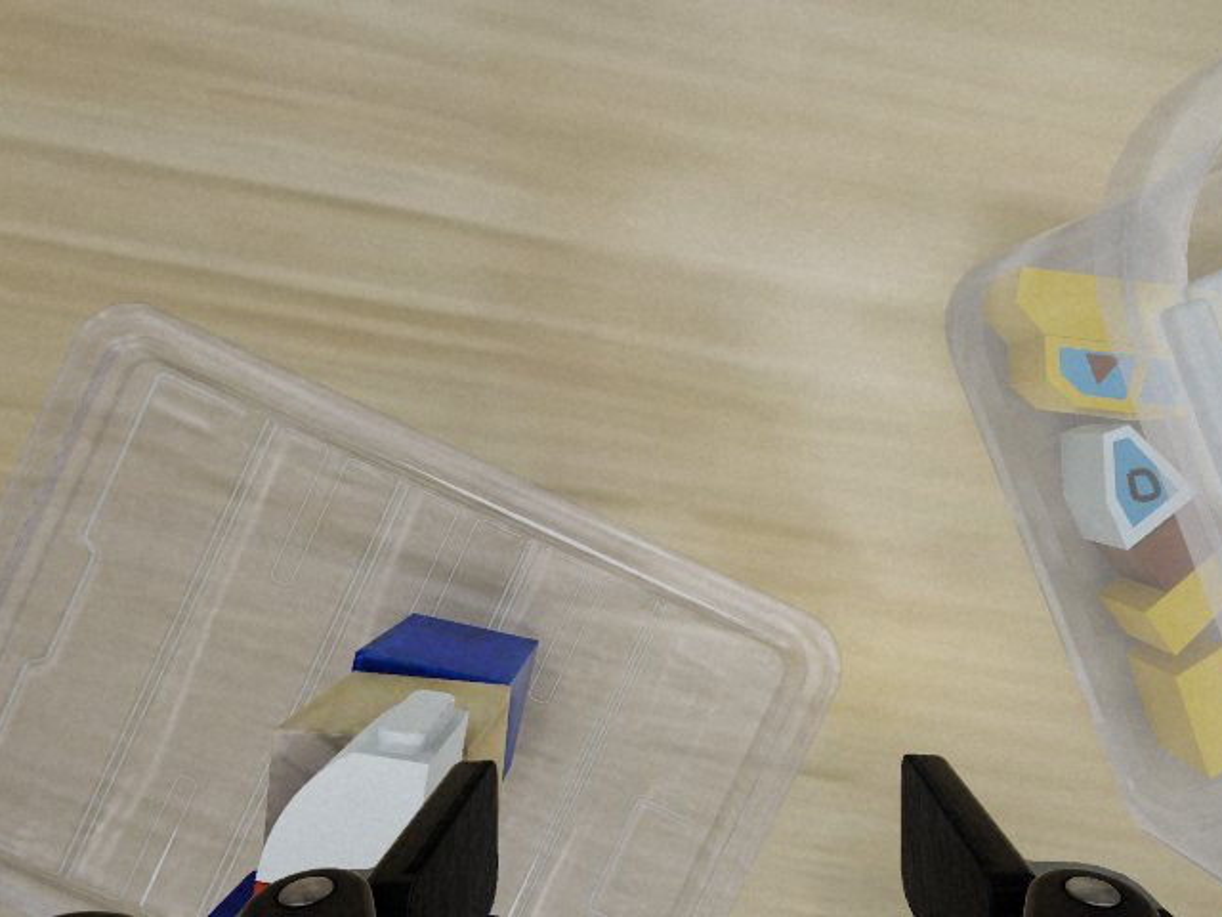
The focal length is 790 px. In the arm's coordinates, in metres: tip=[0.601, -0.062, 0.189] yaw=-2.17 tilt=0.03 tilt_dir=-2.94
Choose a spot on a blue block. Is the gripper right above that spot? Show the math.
Blue block: pixel (476, 654)
Where the gripper would land: (690, 593)
Gap right in the image ≈ -0.072 m
Gap up in the image ≈ -0.015 m
Image right, in the arm's axes = (cos(yaw), sin(yaw)) = (cos(-2.17), sin(-2.17)) = (-0.564, -0.826)
Image up, in the arm's axes = (-sin(yaw), cos(yaw)) = (0.826, -0.564)
Move = gap right · image right + gap up · image up = -0.072 · (-0.564, -0.826) + (-0.015) · (0.826, -0.564) = (0.028, 0.068) m
New position = tip + move = (0.601, -0.062) + (0.028, 0.068) = (0.629, 0.006) m
Distance to move = √(0.028² + 0.068²) = 0.074 m
Lined up (within 0.02 m)? 0.074 ≥ 0.02, so no
